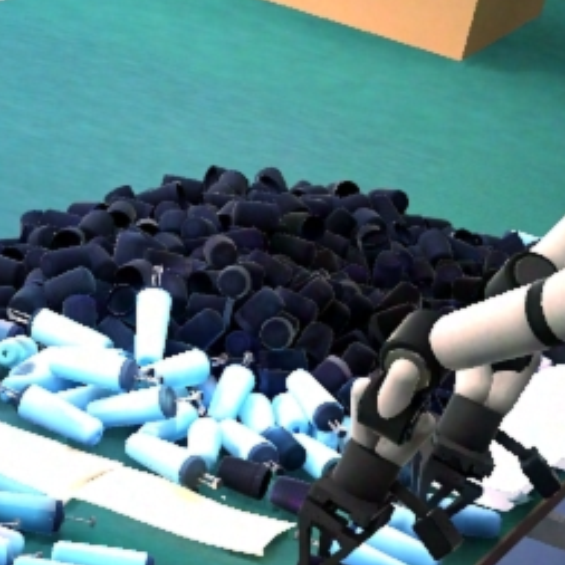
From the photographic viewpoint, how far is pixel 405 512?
13.063 ft

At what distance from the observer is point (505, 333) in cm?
357.5

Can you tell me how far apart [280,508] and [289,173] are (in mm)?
1353

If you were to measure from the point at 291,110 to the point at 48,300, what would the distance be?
4.574ft

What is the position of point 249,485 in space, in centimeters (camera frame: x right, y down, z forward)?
(-3.4, 20.4, 398.6)

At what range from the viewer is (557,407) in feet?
14.736

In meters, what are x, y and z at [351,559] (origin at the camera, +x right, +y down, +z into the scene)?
(0.067, 0.268, 3.842)

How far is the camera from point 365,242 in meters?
4.697

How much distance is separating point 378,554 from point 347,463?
154 mm

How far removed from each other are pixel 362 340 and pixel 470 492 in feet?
1.579

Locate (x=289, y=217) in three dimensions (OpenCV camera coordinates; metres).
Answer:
(0.008, -0.076, 4.648)

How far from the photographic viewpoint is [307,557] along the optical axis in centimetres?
374.6

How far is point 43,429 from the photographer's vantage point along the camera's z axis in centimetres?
404.6

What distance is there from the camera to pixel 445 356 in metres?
3.628

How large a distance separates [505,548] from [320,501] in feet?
1.419

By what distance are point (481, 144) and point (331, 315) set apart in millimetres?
1371

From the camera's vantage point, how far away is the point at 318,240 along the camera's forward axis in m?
4.641

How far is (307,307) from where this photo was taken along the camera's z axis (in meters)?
4.336
